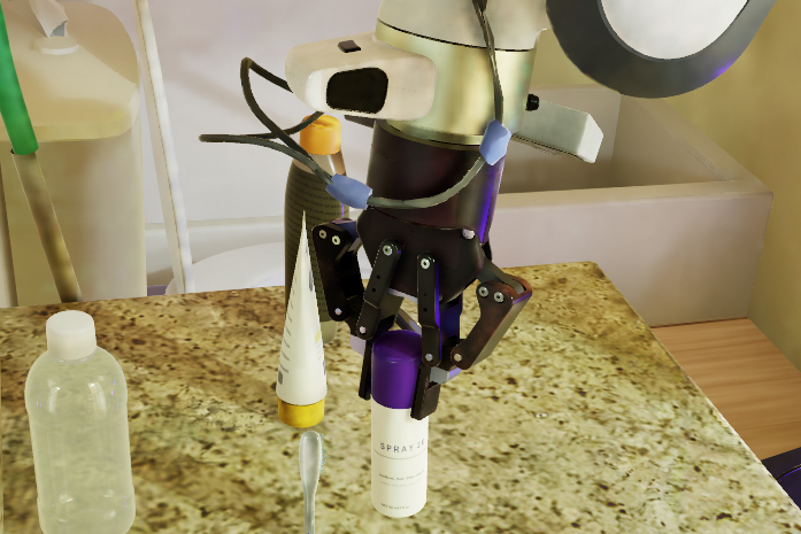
Tell me how wide the white cylindrical container seen at (395, 473) is. Write numbers in words.
Answer: Thirty-five millimetres.
The white lotion tube seen at (305, 366) and the white cylindrical container seen at (395, 473): which is further from the camera?
Answer: The white lotion tube.
